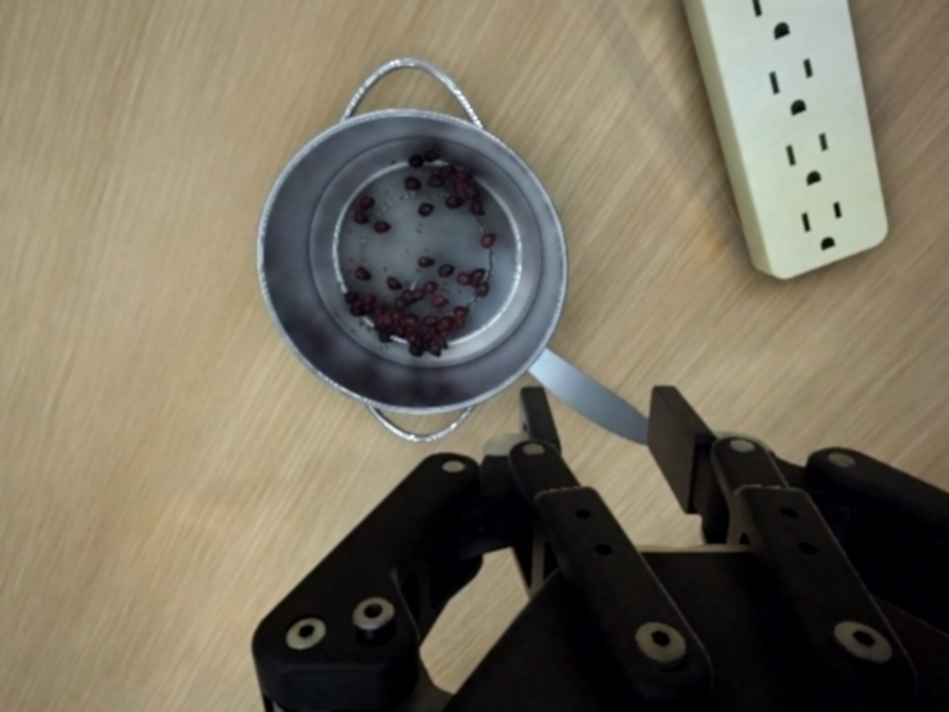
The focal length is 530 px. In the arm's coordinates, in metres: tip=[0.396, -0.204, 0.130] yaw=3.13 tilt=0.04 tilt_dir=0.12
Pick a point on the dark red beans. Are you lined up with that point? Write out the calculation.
Dark red beans: pixel (432, 343)
Spot straight below the gripper: (562, 316)
Offset right in the picture ≈ -0.066 m
Offset up in the picture ≈ -0.011 m
Picture right, in the arm's axes = (cos(yaw), sin(yaw)) = (cos(3.13), sin(3.13)) = (-1.000, 0.012)
Picture up, in the arm's axes = (-sin(yaw), cos(yaw)) = (-0.012, -1.000)
Move = offset right × picture right + offset up × picture up = -0.066 × (-1.000, 0.012) + (-0.011) × (-0.012, -1.000) = (0.066, 0.010) m
Target = tip + move = (0.396, -0.204) + (0.066, 0.010) = (0.462, -0.194) m
Distance to move = √(0.066² + 0.010²) = 0.067 m
Lined up (within 0.02 m)? 0.067 ≥ 0.02, so no
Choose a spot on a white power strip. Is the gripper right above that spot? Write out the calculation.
White power strip: pixel (795, 86)
Spot straight below the gripper: (562, 316)
Offset right in the picture ≈ 0.087 m
Offset up in the picture ≈ 0.101 m
Picture right, in the arm's axes = (cos(yaw), sin(yaw)) = (cos(3.13), sin(3.13)) = (-1.000, 0.012)
Picture up, in the arm's axes = (-sin(yaw), cos(yaw)) = (-0.012, -1.000)
Move = offset right × picture right + offset up × picture up = 0.087 × (-1.000, 0.012) + 0.101 × (-0.012, -1.000) = (-0.088, -0.100) m
Target = tip + move = (0.396, -0.204) + (-0.088, -0.100) = (0.308, -0.304) m
Distance to move = √((-0.088)² + (-0.100)²) = 0.133 m
Lined up (within 0.02 m)? 0.133 ≥ 0.02, so no
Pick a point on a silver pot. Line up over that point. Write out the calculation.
Silver pot: pixel (301, 233)
Spot straight below the gripper: (562, 316)
Offset right in the picture ≈ -0.122 m
Offset up in the picture ≈ 0.047 m
Picture right, in the arm's axes = (cos(yaw), sin(yaw)) = (cos(3.13), sin(3.13)) = (-1.000, 0.012)
Picture up, in the arm's axes = (-sin(yaw), cos(yaw)) = (-0.012, -1.000)
Move = offset right × picture right + offset up × picture up = -0.122 × (-1.000, 0.012) + 0.047 × (-0.012, -1.000) = (0.121, -0.048) m
Target = tip + move = (0.396, -0.204) + (0.121, -0.048) = (0.517, -0.252) m
Distance to move = √(0.121² + (-0.048)²) = 0.130 m
Lined up to begin with (within 0.02 m)? 0.130 ≥ 0.02, so no
